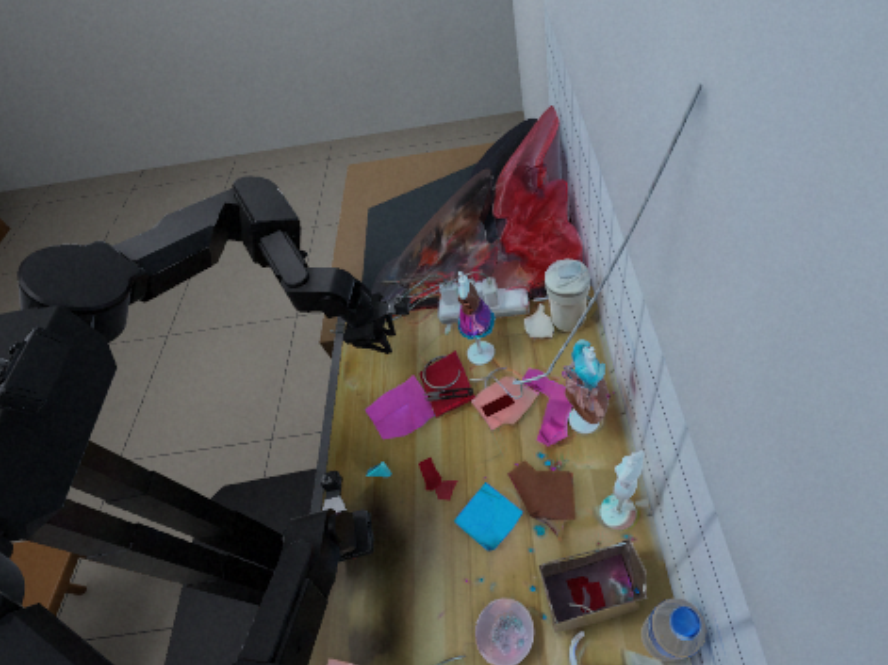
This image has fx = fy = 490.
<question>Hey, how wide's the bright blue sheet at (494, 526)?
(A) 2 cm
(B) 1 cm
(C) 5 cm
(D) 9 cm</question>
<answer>(D)</answer>
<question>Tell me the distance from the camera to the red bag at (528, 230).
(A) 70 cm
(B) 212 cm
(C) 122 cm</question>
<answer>(C)</answer>
